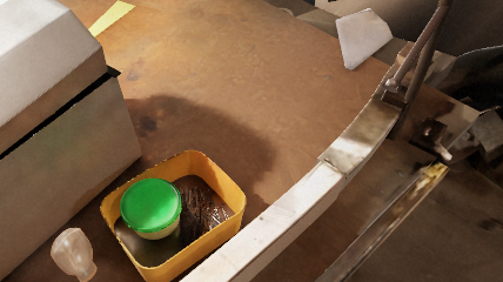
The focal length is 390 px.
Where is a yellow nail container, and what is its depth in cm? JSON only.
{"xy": [167, 253], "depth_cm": 60.2}
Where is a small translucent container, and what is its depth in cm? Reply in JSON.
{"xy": [75, 246], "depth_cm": 57.8}
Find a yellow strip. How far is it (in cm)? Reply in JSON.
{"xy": [105, 19], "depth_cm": 99.3}
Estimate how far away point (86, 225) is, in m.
0.66
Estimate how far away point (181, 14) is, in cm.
99.4
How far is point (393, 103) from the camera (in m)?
0.67
